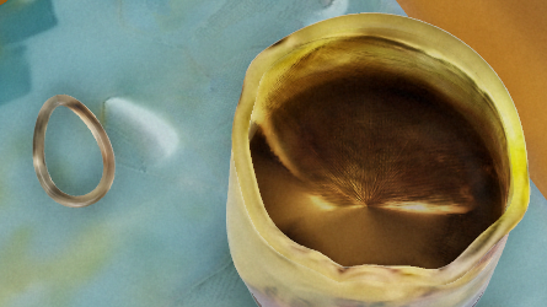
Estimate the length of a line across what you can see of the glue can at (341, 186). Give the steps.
True size ≈ 6.7 cm
Edges: (228, 186), (529, 186)
Size in pixels = 529 - 228 = 301 px
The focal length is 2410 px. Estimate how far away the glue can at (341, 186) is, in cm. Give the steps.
Distance from the camera = focal length · true size / size in pixels = 2410 · 6.7 / 301 = 53.6 cm
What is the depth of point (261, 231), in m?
0.529
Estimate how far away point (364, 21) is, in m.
0.545
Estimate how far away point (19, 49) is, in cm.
61.8
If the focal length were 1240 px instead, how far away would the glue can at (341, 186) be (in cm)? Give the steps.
Distance from the camera = focal length · true size / size in pixels = 1240 · 6.7 / 301 = 27.6 cm
